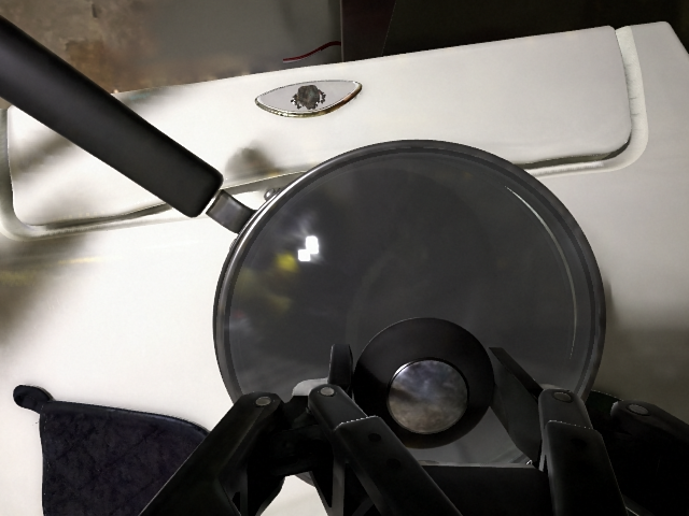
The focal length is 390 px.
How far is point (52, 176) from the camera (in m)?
0.336
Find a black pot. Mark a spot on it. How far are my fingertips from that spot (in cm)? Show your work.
Where the fingertips would meet: pixel (416, 363), depth ≈ 16.7 cm
Black pot: pixel (36, 79), depth ≈ 16.3 cm
Ahead = object depth − fingertip depth = 16.3 − 16.7 = -0.4 cm
Right of the fingertips ≈ -16.0 cm
Down from the fingertips ≈ -12.0 cm
Straight-line distance = √(ahead² + right² + down²) = √((-0.4)² + (-16.0)² + (-12.0)²) = 20.0 cm
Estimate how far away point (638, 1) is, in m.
1.085
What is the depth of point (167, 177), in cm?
18.2
